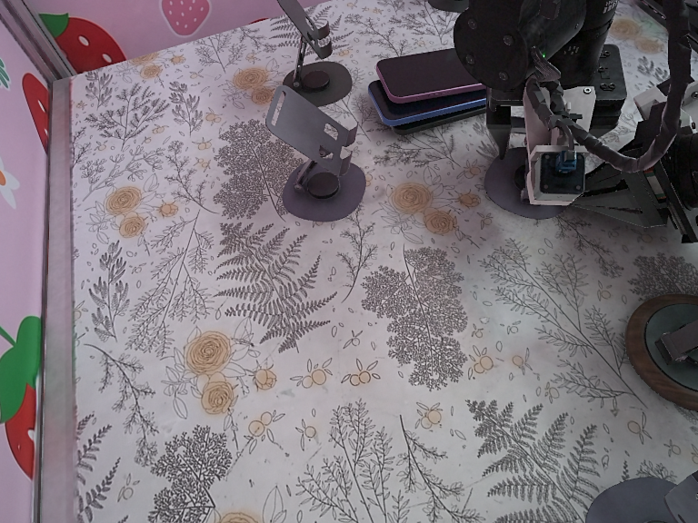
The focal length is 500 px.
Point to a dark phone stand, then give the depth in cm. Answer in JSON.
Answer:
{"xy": [310, 83], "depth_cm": 59.0}

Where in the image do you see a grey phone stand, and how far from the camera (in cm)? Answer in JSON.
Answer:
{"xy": [312, 180], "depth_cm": 50.6}

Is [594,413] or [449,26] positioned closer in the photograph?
[594,413]

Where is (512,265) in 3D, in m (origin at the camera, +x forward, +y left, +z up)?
(0.436, -0.143, -0.004)

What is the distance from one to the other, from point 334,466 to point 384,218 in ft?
0.749

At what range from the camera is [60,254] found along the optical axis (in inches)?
20.30

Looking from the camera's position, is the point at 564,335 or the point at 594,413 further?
the point at 564,335

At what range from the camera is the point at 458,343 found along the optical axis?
1.321 feet

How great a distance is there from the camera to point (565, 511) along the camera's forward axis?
0.331 metres

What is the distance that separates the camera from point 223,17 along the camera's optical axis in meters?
0.737

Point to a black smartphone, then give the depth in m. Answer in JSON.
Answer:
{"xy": [398, 131], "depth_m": 0.527}

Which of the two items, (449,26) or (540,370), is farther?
(449,26)

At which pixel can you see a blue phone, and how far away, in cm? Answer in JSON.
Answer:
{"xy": [383, 103], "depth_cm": 53.2}

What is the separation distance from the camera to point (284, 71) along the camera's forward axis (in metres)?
0.623

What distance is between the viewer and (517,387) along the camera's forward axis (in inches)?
14.90

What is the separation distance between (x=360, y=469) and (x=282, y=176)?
0.302 m

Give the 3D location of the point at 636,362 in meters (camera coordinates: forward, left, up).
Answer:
(0.372, -0.214, -0.076)

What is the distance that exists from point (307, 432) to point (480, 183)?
284 millimetres

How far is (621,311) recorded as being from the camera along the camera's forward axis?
402 mm

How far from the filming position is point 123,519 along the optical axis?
35.7 cm

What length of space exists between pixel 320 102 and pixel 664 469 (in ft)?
1.563
